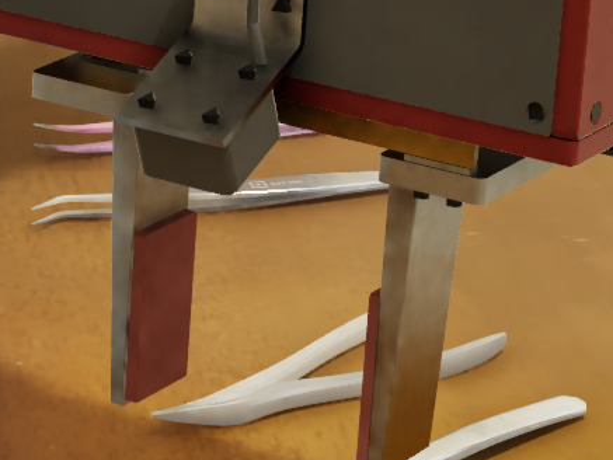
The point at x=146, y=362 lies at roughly 97 centimeters from the camera.
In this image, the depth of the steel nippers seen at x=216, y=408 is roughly 102 centimeters.
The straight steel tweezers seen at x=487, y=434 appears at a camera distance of 101 centimeters.
